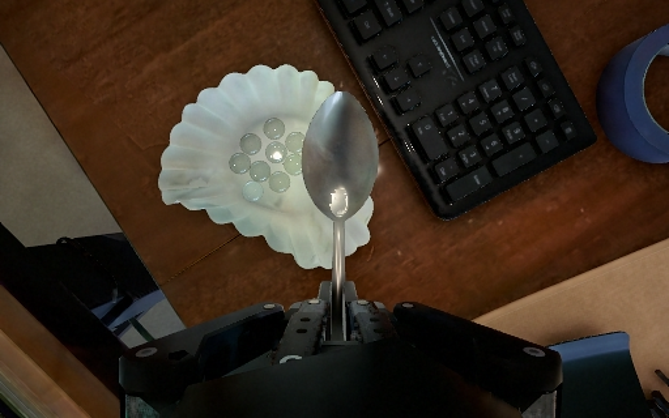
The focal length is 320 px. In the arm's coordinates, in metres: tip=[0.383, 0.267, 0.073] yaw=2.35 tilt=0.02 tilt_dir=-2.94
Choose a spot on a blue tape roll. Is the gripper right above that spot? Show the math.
Blue tape roll: at (621, 119)
Where the gripper would land: (335, 267)
Error right in the picture: about 0.230 m
Error up in the picture: about 0.122 m
Picture right, in the arm's axes = (cos(yaw), sin(yaw)) = (cos(2.35), sin(2.35)) = (-0.703, 0.711)
Picture up, in the arm's axes = (-sin(yaw), cos(yaw)) = (-0.711, -0.703)
Move = error right * picture right + error up * picture up = 0.230 * (-0.703, 0.711) + 0.122 * (-0.711, -0.703) = (-0.248, 0.078) m
Goal = tip + move = (0.383, 0.267) + (-0.248, 0.078) = (0.135, 0.345) m
Distance to move = sqrt((-0.248)^2 + 0.078^2) = 0.260 m
Lined up (within 0.02 m)? 0.260 >= 0.02, so no
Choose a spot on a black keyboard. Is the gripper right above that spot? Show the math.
Black keyboard: at (480, 118)
Where the gripper would land: (335, 267)
Error right in the picture: about 0.115 m
Error up in the picture: about 0.122 m
Picture right, in the arm's axes = (cos(yaw), sin(yaw)) = (cos(2.35), sin(2.35)) = (-0.703, 0.711)
Picture up, in the arm's axes = (-sin(yaw), cos(yaw)) = (-0.711, -0.703)
Move = error right * picture right + error up * picture up = 0.115 * (-0.703, 0.711) + 0.122 * (-0.711, -0.703) = (-0.168, -0.004) m
Goal = tip + move = (0.383, 0.267) + (-0.168, -0.004) = (0.215, 0.263) m
Distance to move = sqrt((-0.168)^2 + (-0.004)^2) = 0.168 m
Lined up (within 0.02 m)? 0.168 >= 0.02, so no
